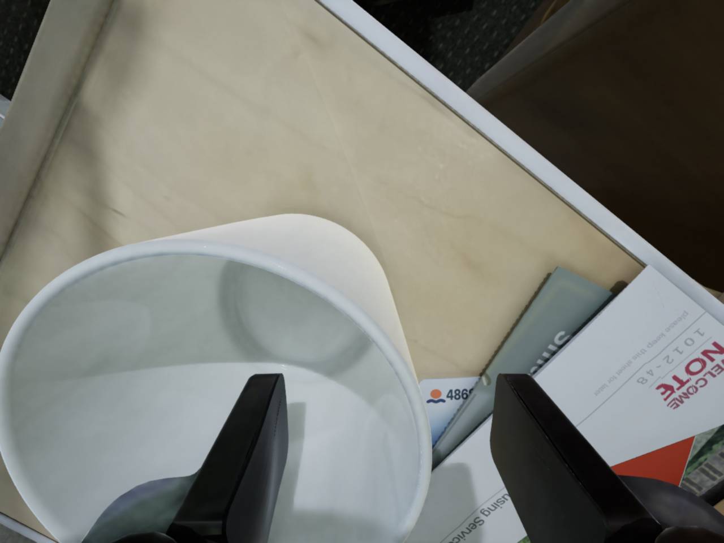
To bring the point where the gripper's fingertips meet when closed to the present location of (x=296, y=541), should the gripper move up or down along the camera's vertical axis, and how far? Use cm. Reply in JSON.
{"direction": "down", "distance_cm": 4.3}

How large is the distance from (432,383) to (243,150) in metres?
0.139

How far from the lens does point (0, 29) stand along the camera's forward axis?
768 millimetres

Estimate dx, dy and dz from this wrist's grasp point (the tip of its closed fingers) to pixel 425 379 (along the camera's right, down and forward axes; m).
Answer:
(0.025, 0.023, 0.093)

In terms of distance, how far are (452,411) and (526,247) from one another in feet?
0.290

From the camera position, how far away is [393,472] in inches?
3.59

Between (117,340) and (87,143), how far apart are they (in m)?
0.106

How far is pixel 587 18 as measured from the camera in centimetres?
24.9

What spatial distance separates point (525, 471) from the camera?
0.065 metres

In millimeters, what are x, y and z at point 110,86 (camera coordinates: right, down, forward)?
(-104, -77, 150)

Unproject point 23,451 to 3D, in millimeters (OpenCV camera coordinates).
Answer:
(-74, 40, 79)

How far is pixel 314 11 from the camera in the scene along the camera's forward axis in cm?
13.9

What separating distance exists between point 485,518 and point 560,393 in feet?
0.271

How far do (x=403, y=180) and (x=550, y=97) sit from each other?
27.8 centimetres

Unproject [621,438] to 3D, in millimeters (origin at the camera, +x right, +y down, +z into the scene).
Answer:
(123, 79, 172)

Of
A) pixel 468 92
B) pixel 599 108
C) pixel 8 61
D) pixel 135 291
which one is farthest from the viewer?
pixel 8 61

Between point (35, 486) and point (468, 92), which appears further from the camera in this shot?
point (468, 92)

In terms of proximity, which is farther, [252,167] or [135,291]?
[252,167]

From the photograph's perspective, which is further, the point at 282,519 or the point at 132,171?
the point at 132,171

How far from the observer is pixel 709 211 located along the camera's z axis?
0.331 m

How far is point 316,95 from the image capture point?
14.7 cm

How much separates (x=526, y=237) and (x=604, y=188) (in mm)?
385

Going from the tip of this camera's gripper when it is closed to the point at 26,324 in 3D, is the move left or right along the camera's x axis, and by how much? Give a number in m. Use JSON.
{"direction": "left", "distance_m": 0.070}

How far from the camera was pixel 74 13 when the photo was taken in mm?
140

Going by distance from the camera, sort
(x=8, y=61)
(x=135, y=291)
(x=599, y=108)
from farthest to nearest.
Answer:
(x=8, y=61)
(x=599, y=108)
(x=135, y=291)

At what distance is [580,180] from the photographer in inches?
19.18

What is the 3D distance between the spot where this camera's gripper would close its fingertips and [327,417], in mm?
65
